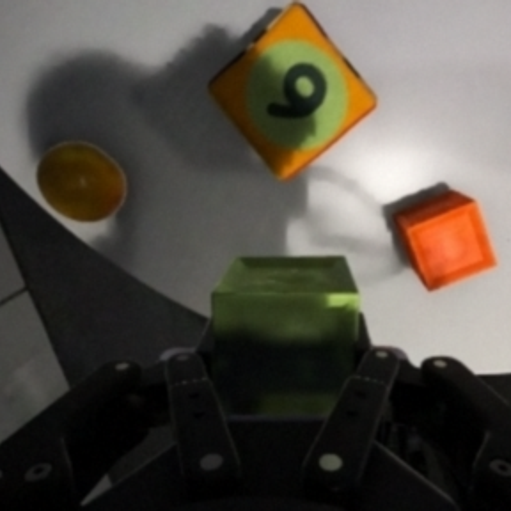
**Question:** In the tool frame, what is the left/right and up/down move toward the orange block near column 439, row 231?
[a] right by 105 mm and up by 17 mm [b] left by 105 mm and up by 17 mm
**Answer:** [a]

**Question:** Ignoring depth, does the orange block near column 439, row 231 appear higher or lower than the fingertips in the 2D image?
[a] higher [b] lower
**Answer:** [a]

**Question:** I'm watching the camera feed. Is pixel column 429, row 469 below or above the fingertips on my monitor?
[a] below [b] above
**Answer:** [a]

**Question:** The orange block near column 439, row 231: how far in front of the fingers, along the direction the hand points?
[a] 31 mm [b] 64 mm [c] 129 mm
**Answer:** [c]

